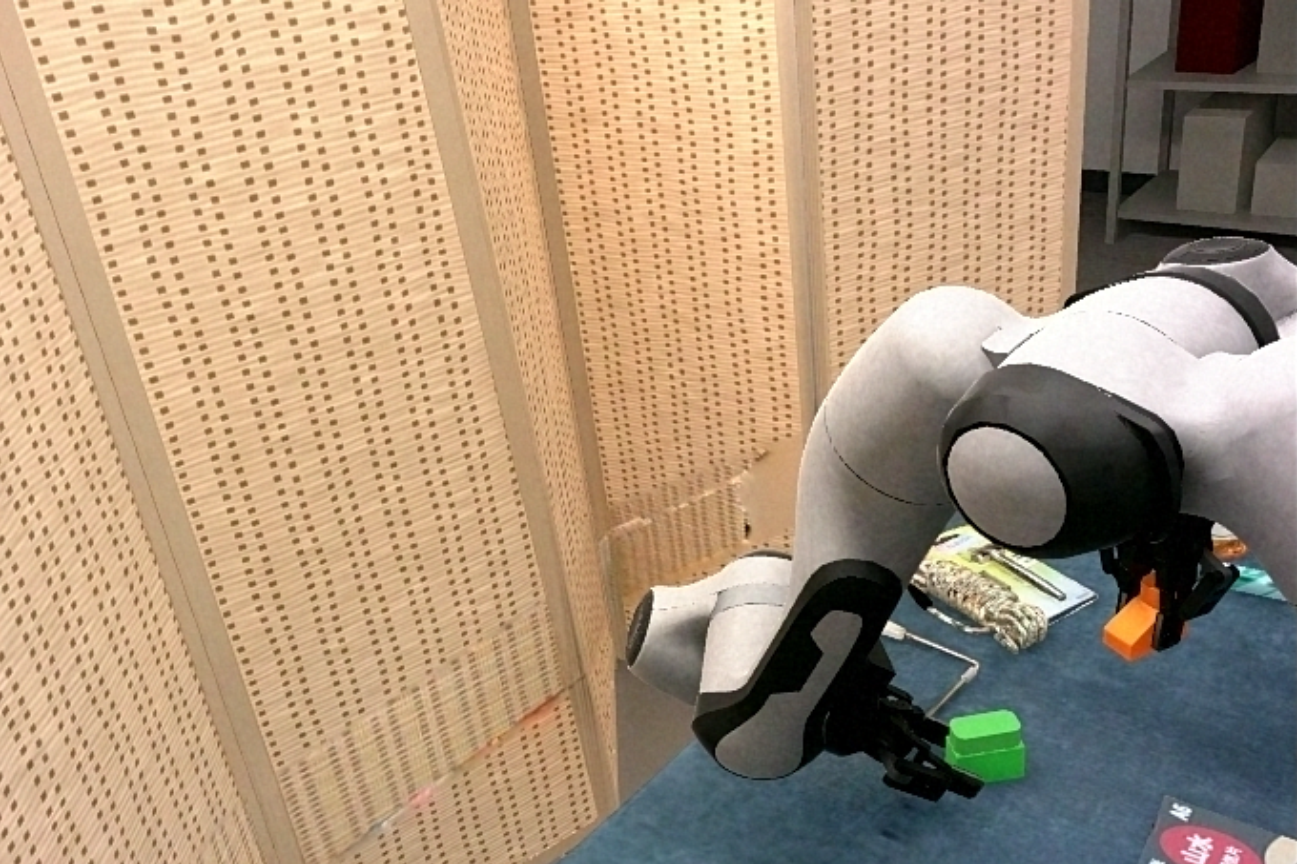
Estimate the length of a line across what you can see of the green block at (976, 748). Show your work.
Physical span ≈ 6.7 cm
Edge pixels: (946, 754), (1021, 741)
Span in pixels = sqrt((1021 - 946)^2 + (754 - 741)^2) = 76 px
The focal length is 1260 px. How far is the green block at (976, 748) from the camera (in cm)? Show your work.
Depth = focal length * physical span / span in pixels = 1260 * 6.7 / 76 = 111.1 cm
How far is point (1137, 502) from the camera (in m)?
0.60
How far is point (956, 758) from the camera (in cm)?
113.5
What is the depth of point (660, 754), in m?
2.33
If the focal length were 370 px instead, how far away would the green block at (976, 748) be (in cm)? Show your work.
Depth = focal length * physical span / span in pixels = 370 * 6.7 / 76 = 32.6 cm
